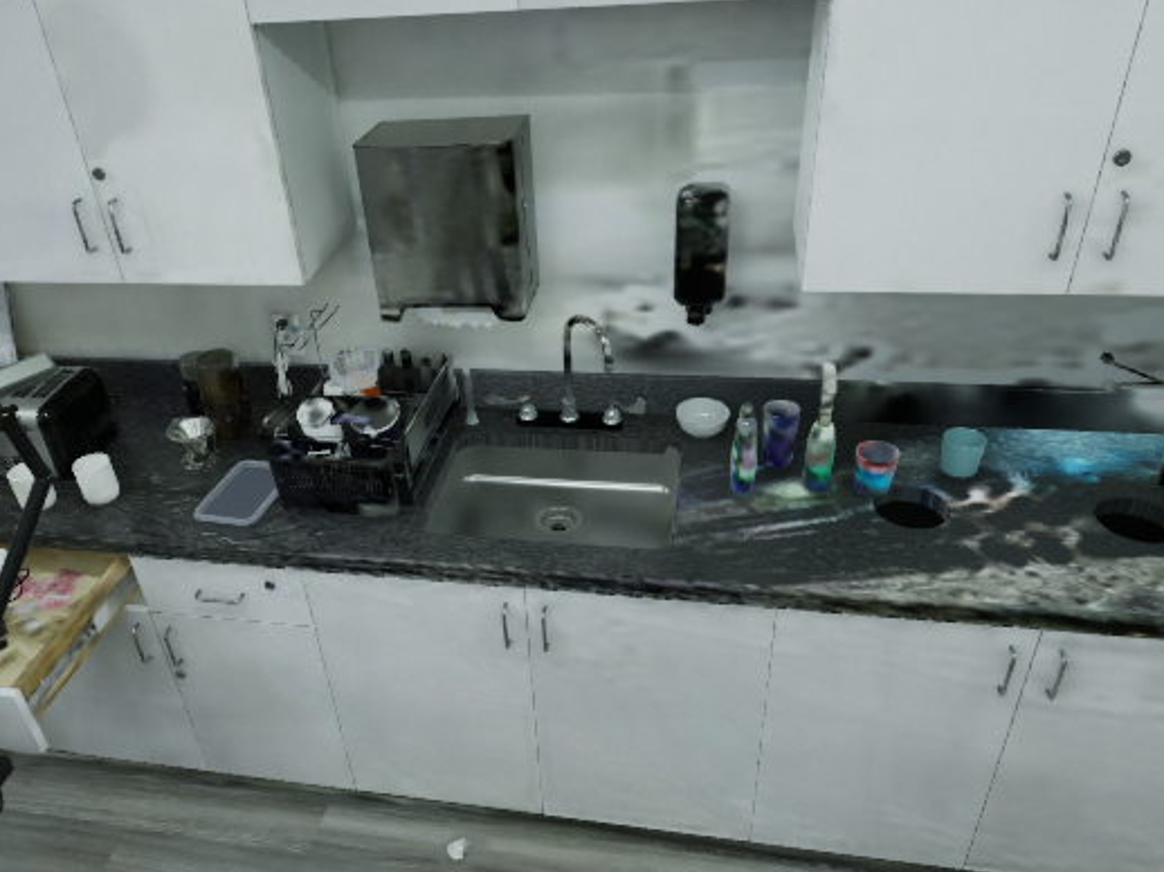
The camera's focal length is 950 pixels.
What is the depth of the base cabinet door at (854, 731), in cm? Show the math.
Real span: about 44.6 cm
Opposite edges: (764, 721), (1001, 748)
Apparent span = sqrt((1001 - 764)^2 + (748 - 721)^2) = 239 px
Distance = focal length * real span / apparent span = 950 * 44.6 / 239 = 177.3 cm
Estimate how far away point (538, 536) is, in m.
2.15
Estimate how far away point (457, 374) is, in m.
2.31
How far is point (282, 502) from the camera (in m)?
2.02
